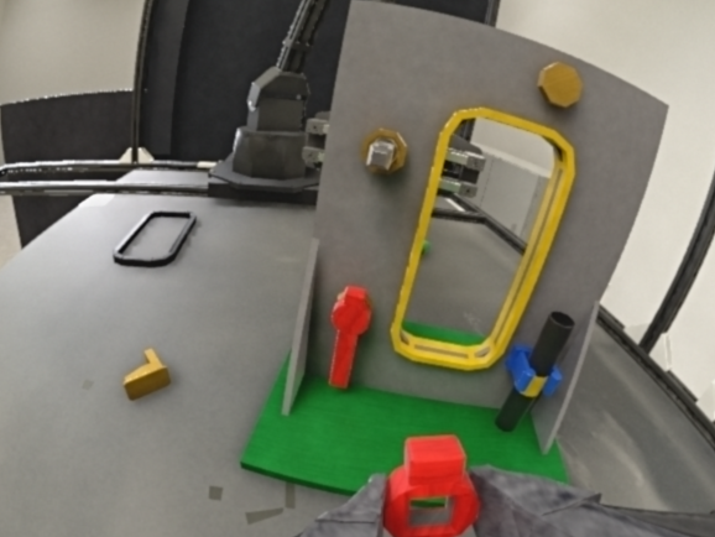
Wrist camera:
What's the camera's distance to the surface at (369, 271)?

190 mm

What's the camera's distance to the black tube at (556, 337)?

167 mm

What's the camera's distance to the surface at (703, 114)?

821 mm

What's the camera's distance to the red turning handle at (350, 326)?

188 mm

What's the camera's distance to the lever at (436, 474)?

57 mm

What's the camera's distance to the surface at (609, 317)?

358 mm

